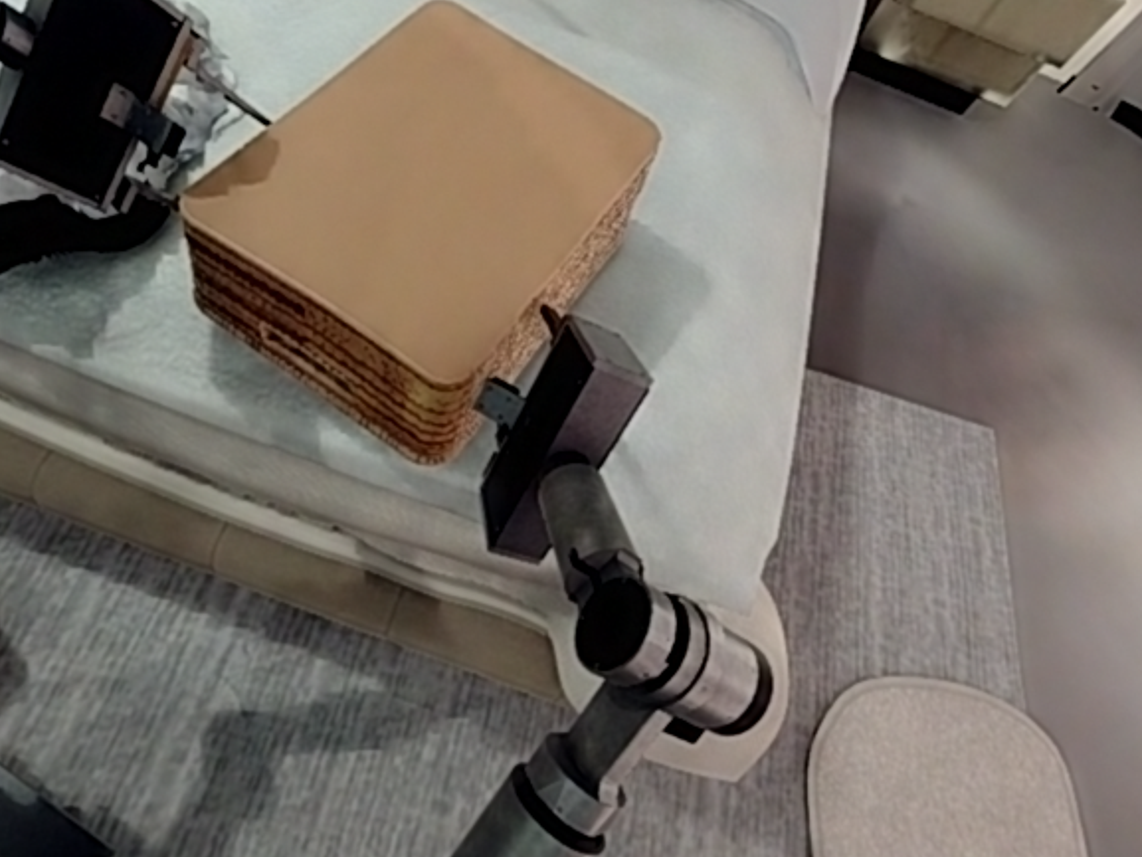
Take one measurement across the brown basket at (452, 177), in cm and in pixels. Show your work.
Real size: about 40.2 cm
Edges: (285, 370), (532, 48)
Size in pixels = sqrt((532 - 285)^2 + (370 - 48)^2) = 406 px
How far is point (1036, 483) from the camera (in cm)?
133.5
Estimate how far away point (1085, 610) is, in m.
1.23
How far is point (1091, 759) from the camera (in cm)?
109.7
